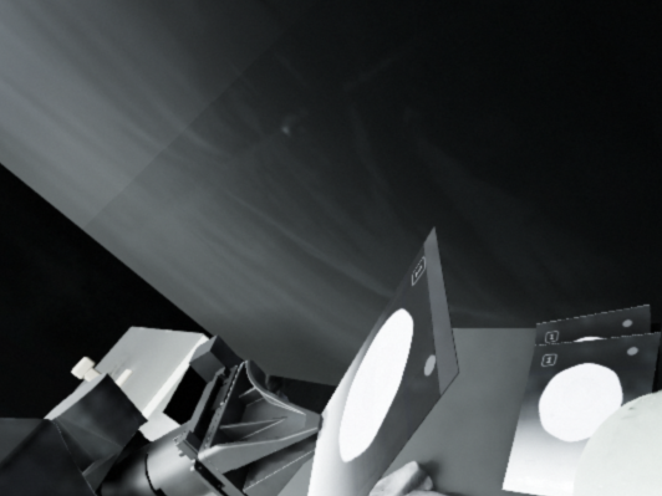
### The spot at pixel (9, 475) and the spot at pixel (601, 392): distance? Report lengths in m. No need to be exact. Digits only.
0.56

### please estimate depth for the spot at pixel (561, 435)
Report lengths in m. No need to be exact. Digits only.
0.52

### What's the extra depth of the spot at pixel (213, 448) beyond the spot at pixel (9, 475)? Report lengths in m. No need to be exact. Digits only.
0.32

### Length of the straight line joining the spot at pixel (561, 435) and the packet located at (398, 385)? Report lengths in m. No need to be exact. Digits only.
0.35

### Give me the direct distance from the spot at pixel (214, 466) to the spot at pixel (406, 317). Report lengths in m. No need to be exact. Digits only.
0.18

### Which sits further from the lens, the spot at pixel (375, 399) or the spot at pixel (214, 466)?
spot at pixel (214, 466)

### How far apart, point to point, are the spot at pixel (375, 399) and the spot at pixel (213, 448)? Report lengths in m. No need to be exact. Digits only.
0.15

